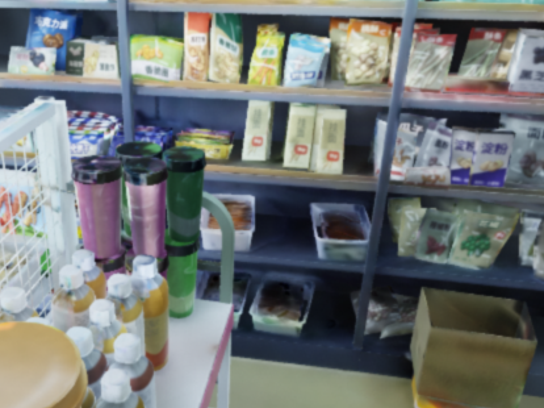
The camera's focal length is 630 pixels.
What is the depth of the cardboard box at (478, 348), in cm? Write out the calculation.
True size ~ 41.3 cm
Edge pixels: (412, 336), (532, 359)
Size in the image = sqrt((532 - 412)**2 + (359 - 336)**2) = 122 px
Depth = focal length * true size / size in the image = 630 * 41.3 / 122 = 213.3 cm
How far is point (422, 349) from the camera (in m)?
2.210
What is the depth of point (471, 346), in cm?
208.4
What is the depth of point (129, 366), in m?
0.737
